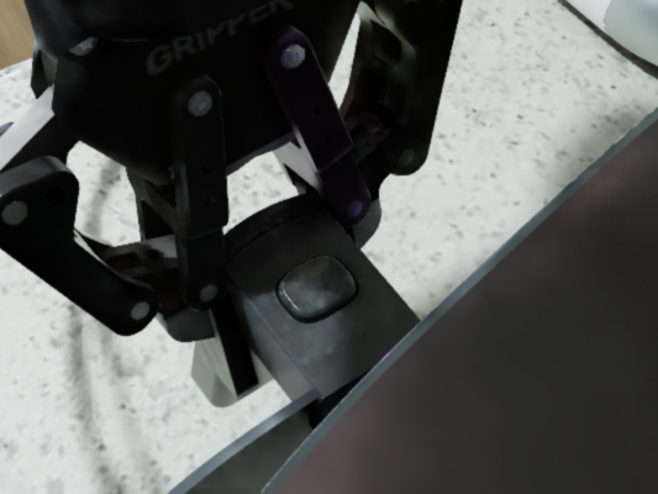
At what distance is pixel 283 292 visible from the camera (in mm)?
308

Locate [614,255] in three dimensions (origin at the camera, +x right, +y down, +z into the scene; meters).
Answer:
(0.038, 0.001, 0.160)

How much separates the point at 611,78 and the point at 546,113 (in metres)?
0.039

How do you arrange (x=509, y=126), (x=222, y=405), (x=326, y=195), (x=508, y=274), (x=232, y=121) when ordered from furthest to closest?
1. (x=509, y=126)
2. (x=222, y=405)
3. (x=326, y=195)
4. (x=232, y=121)
5. (x=508, y=274)

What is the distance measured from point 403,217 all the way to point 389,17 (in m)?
0.219

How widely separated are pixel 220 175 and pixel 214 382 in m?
0.122

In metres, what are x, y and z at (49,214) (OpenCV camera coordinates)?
(-0.062, -0.007, 0.271)

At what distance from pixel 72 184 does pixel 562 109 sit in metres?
0.327

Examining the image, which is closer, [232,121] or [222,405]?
[232,121]

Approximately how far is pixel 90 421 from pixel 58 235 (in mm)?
201

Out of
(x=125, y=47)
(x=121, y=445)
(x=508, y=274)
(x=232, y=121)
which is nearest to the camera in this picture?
(x=508, y=274)

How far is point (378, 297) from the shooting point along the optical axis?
31.0 cm

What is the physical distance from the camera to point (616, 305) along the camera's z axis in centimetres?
15.6

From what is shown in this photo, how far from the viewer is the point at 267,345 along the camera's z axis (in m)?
0.313

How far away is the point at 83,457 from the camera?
45.4 centimetres

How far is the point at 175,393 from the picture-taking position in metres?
0.469

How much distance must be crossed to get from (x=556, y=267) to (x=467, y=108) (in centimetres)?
39.7

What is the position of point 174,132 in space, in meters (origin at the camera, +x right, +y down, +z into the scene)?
(-0.035, -0.026, 0.278)

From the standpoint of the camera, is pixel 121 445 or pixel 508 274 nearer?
pixel 508 274

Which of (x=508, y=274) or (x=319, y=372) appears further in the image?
(x=319, y=372)

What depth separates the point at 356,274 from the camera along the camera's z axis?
313mm

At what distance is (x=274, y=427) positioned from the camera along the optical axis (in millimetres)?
303

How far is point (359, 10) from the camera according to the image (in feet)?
1.051
